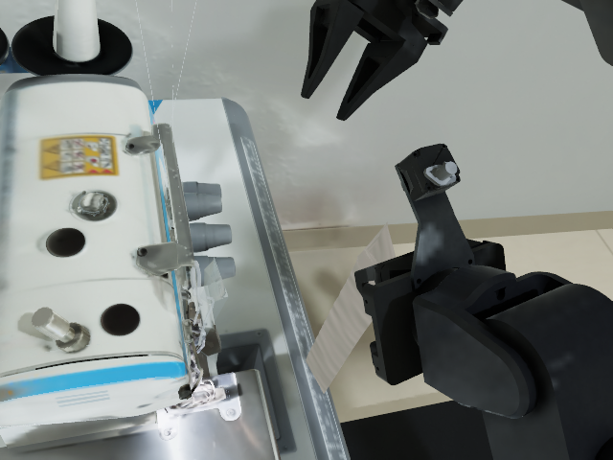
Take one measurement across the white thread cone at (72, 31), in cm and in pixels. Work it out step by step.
True span: about 4.7 cm
Edges: (53, 31), (98, 31)
Apparent span = 98 - 53 = 45 px
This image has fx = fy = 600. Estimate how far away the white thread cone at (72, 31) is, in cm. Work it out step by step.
Distance from the camera = focal length * true span / apparent span = 600 * 4.7 / 45 = 62.7 cm
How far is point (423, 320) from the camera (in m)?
0.333
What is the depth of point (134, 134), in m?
0.489
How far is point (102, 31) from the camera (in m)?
0.721
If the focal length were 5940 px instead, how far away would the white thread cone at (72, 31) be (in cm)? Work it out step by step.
Distance from the camera = focal length * true span / apparent span = 5940 * 4.7 / 45 = 620.4 cm
